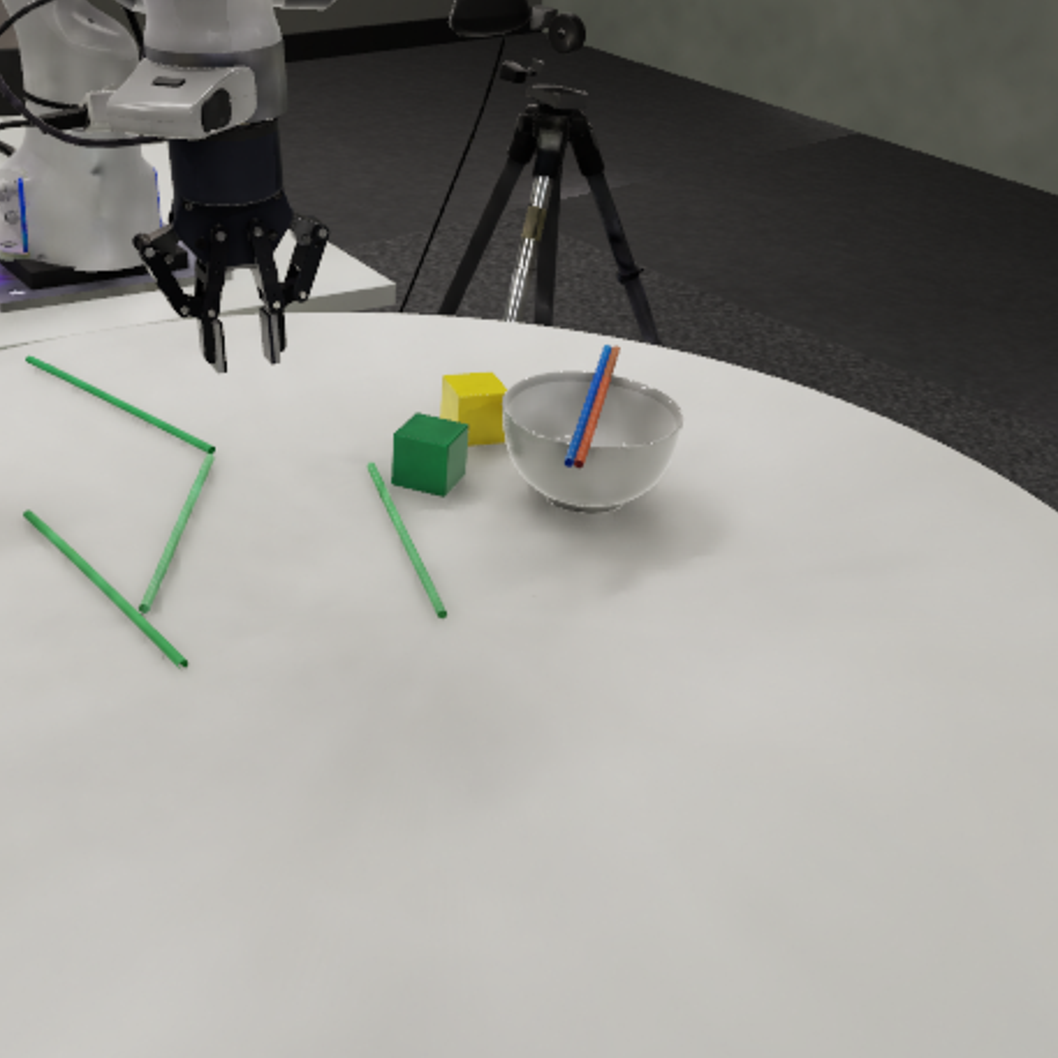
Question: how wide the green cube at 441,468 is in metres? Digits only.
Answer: 0.07

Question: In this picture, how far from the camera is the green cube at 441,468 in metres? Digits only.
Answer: 1.40

